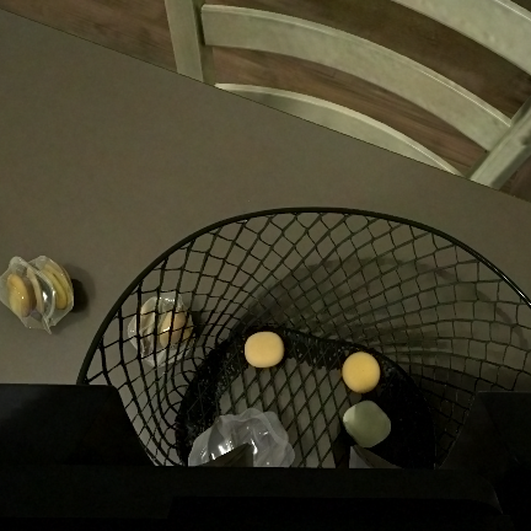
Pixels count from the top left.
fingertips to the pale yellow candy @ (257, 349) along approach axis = 0.114 metres
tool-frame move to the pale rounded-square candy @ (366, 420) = Right by 0.034 metres; down by 0.079 metres; forward by 0.088 metres
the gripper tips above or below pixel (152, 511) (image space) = Above
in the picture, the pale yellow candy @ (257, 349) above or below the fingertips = Above
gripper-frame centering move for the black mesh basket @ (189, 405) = Left by 0.068 metres; down by 0.071 metres
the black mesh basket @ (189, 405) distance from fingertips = 0.136 metres
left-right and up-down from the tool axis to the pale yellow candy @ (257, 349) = Left by 0.030 metres; down by 0.047 metres
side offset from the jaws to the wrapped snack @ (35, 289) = Left by 0.151 metres
